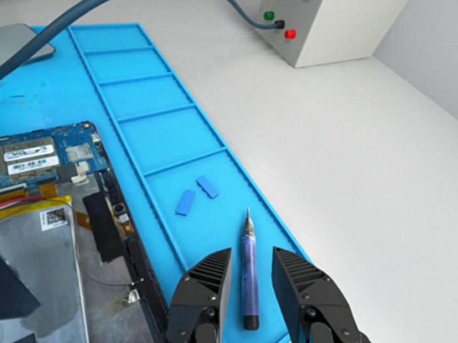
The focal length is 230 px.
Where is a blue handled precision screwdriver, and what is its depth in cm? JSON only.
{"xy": [248, 261], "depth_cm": 17.7}
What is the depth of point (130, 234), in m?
0.175
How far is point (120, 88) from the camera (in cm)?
26.8
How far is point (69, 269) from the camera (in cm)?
14.9
